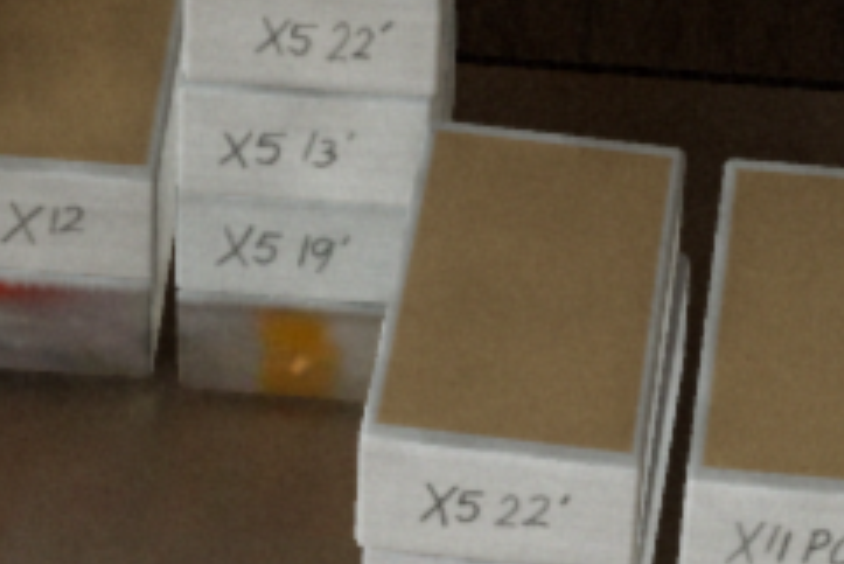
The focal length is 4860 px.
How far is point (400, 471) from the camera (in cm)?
156.2
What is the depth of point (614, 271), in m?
1.638
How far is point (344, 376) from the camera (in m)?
1.778
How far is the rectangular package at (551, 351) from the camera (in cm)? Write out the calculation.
Real span ≈ 9.3 cm
Edges: (381, 329), (661, 366)
Span in the image = √((661 - 381)² + (366 - 329)²) = 282 px
Depth = focal length × real span / span in the image = 4860 × 9.3 / 282 = 160.3 cm
